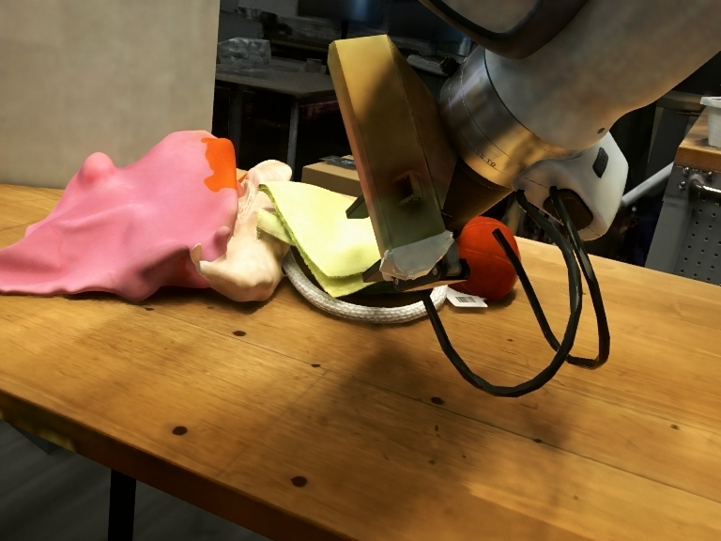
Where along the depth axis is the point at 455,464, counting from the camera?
About 408mm from the camera.
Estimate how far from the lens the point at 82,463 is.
Approximately 1689mm.
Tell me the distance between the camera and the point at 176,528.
1532mm or so.
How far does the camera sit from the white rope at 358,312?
565mm.
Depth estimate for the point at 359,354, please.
I'd say 520mm.
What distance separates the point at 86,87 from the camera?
Looks like 767mm.
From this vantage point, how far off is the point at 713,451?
It's roughly 461mm from the lens.
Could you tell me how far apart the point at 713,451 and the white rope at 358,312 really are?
My estimate is 274mm.
